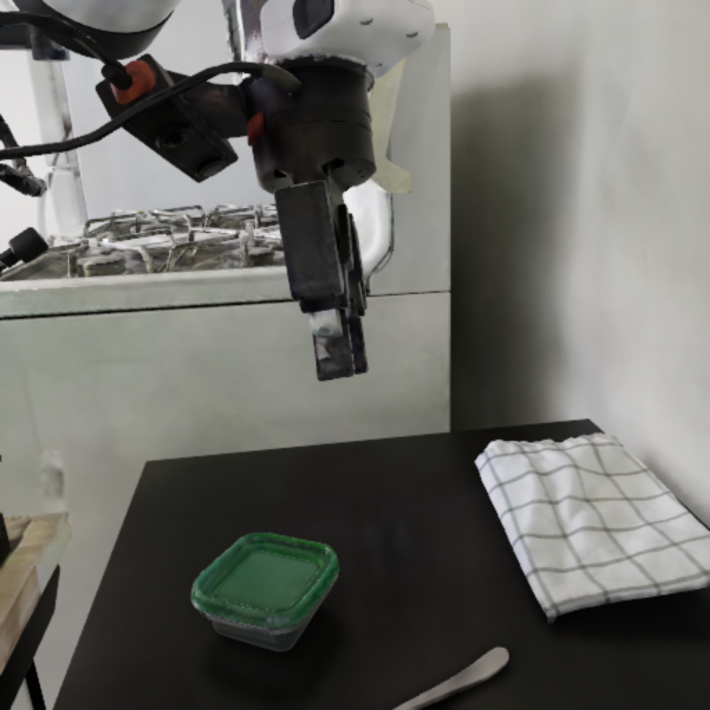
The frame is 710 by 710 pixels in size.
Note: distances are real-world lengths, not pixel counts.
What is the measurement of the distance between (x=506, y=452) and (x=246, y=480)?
0.260m

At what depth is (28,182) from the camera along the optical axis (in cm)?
36.5

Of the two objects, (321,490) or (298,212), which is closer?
(298,212)

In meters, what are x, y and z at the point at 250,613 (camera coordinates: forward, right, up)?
(0.425, -0.068, -0.167)

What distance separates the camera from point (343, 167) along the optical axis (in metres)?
0.382

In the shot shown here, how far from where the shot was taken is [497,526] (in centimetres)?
57.0

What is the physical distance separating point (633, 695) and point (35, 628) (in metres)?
0.494

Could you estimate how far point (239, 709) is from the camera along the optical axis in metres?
0.400

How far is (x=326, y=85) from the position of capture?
37.1 cm

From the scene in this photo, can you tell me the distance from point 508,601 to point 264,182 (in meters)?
0.339

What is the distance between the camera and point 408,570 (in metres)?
0.518

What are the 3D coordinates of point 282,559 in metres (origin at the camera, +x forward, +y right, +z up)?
(0.489, -0.054, -0.152)

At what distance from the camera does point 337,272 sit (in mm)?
340

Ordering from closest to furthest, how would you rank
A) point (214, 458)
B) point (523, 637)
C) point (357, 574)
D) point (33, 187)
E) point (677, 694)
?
point (33, 187), point (677, 694), point (523, 637), point (357, 574), point (214, 458)

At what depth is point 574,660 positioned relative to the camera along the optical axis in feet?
1.392

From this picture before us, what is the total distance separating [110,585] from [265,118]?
37.3 cm

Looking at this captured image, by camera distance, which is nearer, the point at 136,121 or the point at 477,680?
the point at 136,121
